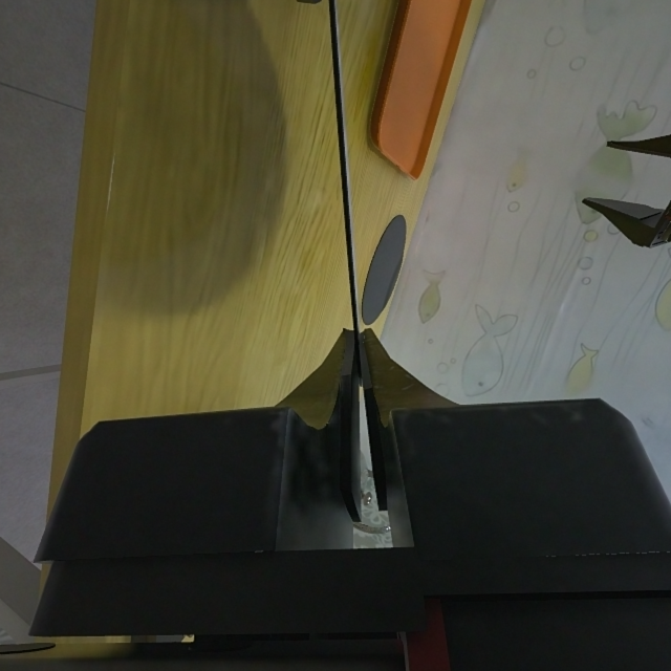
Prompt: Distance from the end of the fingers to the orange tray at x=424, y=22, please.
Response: 0.428 m.

